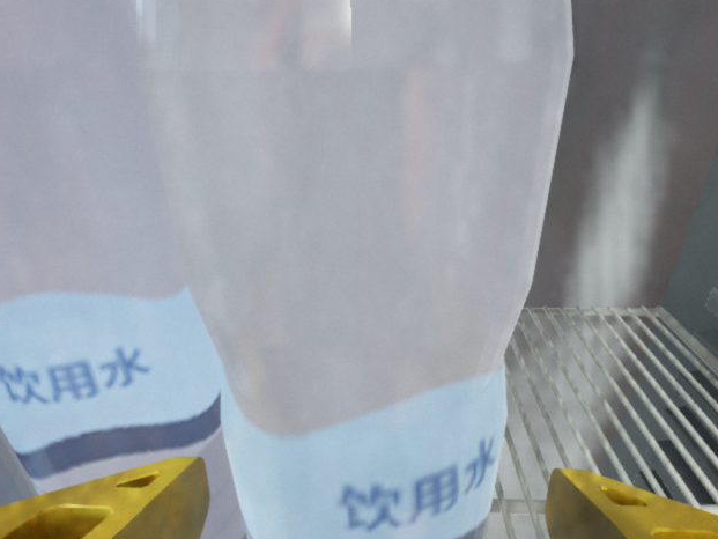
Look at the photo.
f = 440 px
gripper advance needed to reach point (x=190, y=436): 2.0 cm
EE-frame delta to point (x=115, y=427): 5.8 cm to the left, 0.4 cm up, 0.9 cm forward
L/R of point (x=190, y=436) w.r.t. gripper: left
